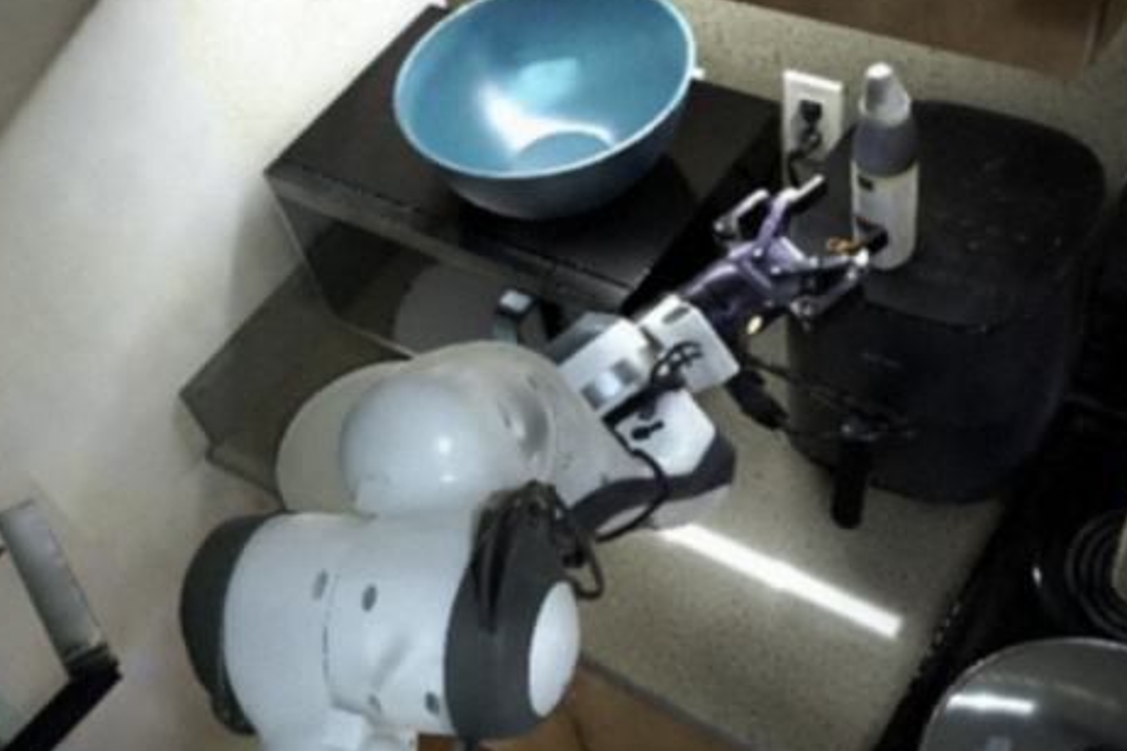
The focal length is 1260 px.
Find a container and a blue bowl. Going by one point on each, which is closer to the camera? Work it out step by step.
Container: pixel (876, 145), depth ≈ 101.9 cm
Blue bowl: pixel (550, 93), depth ≈ 135.1 cm
Compare the depths: 101.9 < 135.1
Closer to the camera: container
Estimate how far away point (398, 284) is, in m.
1.405
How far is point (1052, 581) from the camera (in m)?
1.195
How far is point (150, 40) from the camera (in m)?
1.262
